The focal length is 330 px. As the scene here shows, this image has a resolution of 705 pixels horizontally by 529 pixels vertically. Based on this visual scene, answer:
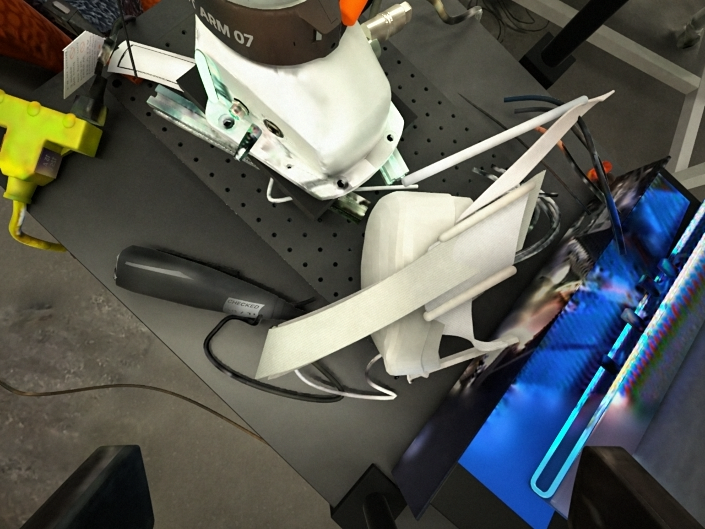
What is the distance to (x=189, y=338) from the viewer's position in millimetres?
375

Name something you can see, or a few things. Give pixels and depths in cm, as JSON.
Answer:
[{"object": "yellow power splitter", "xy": [43, 131], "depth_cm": 34.4}, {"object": "white vr headset", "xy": [410, 265], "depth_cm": 29.6}, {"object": "dark grey power adapter", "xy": [202, 280], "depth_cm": 34.3}]

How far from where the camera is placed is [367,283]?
351 millimetres

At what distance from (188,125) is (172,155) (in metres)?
0.05

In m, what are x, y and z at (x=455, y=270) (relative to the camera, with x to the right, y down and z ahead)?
(0.095, 0.006, 0.306)

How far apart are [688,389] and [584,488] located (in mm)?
293

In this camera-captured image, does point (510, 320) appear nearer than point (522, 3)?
Yes

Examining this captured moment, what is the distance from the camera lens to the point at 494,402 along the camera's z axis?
326 millimetres

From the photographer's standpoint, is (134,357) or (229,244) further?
(134,357)

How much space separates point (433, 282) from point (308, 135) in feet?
0.57

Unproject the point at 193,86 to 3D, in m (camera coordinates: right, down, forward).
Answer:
(-0.167, -0.187, 0.347)

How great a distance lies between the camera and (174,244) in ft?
1.26

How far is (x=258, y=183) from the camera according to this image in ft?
1.29

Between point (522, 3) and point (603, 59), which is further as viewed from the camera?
point (603, 59)

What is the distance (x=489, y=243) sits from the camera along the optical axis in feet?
1.04

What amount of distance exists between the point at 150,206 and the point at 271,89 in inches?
8.56

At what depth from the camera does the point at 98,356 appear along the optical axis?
3.366 ft

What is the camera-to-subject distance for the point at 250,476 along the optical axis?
1.05 meters
